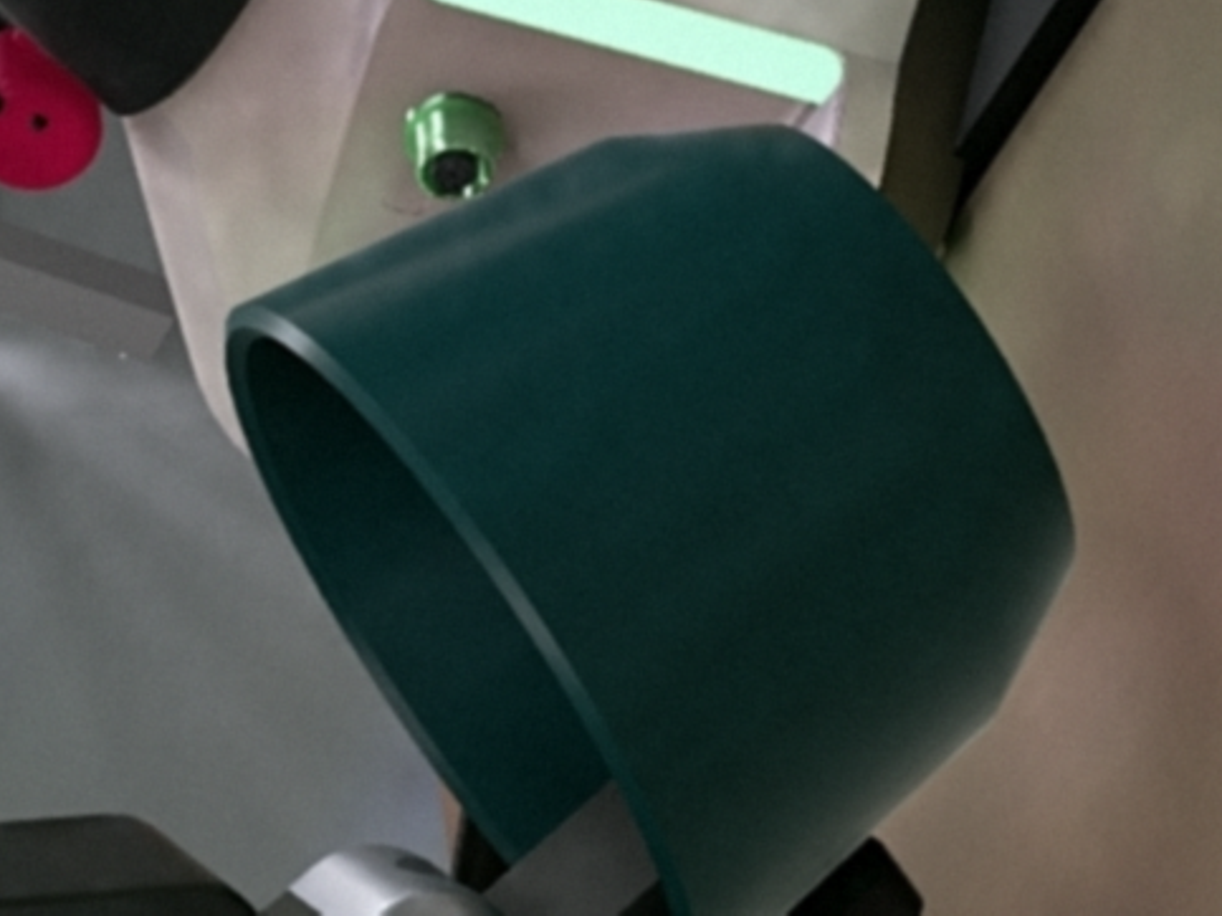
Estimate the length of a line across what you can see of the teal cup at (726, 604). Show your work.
Actual span ≈ 5.8 cm
Edge pixels: (514, 179), (851, 852)
Span in the image = √((851 - 514)² + (852 - 179)²) = 753 px
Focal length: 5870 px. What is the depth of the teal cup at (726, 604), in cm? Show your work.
Distance = focal length · actual span / span in the image = 5870 · 5.8 / 753 = 45.2 cm
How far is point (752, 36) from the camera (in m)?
1.01
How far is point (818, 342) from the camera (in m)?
0.44
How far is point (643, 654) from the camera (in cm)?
43.1
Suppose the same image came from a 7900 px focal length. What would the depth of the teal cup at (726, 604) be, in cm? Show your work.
Distance = focal length · actual span / span in the image = 7900 · 5.8 / 753 = 60.8 cm
